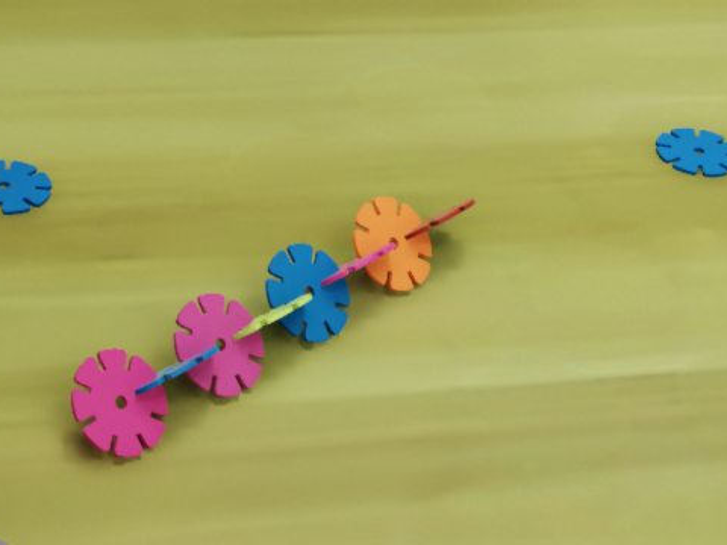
Between the yellow green snowflake block seen at <277, 314> and pixel <529, 211>, the object deeper in the scene is pixel <529, 211>.
Going straight from the yellow green snowflake block seen at <277, 314> to pixel <529, 211> covers 5.7 in.
The range from the camera to the pink snowflake block seen at <190, 344> is 27.0 in.
